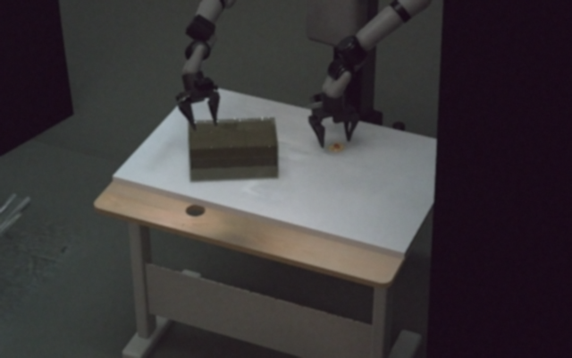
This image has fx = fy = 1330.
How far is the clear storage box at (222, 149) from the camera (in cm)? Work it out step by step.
True span ≈ 22.8 cm
Edge pixels: (188, 151), (278, 147)
Span in the image = √((278 − 188)² + (151 − 147)²) = 90 px
Depth = focal length × true span ÷ span in the image = 1330 × 22.8 ÷ 90 = 336.9 cm
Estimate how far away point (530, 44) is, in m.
1.737
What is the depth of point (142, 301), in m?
3.642
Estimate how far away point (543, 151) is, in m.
1.822
